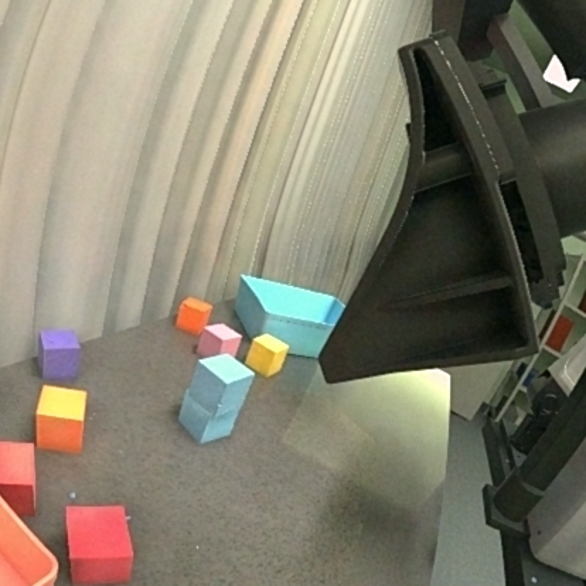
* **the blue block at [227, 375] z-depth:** 20.3 in.
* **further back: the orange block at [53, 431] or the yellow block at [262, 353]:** The yellow block.
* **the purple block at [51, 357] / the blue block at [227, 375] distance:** 11.0 in.
